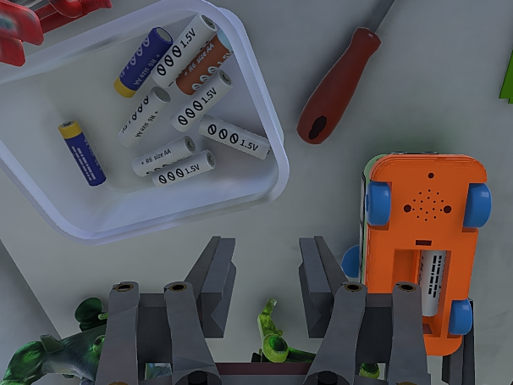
the blue battery seen at (145, 64) offset from the gripper tips along pointing direction:
2.7 inches
the red screwdriver left-right offset from the fingertips:
1.7 inches right
the blue battery seen at (145, 64) lateral side relative to the gripper:
Left
the white battery seen at (200, 25) horizontal side vs hand:
Left
the surface at (471, 336) left-right relation to gripper:
Right
depth at the red screwdriver:
9.1 inches
the surface at (100, 334) lateral offset from jaws:
6.4 inches left
